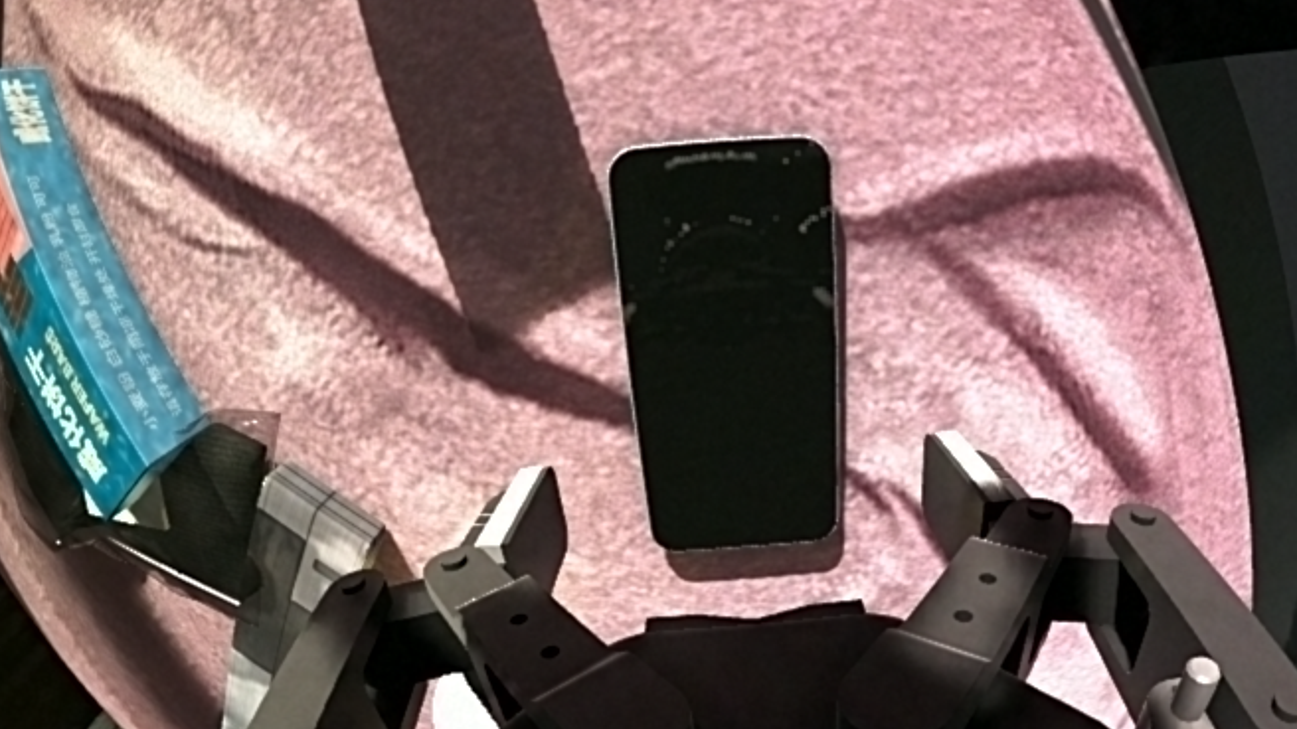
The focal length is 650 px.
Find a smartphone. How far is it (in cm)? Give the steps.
Pixel: (772, 338)
Opposite edges: (624, 351), (837, 335)
Size in the image = sqrt((837 - 624)**2 + (351 - 335)**2) = 214 px
Real size ~ 7.1 cm
Distance = focal length * real size / size in the image = 650 * 7.1 / 214 = 21.6 cm
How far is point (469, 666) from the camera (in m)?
0.10
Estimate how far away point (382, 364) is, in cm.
21.7
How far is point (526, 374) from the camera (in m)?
0.22
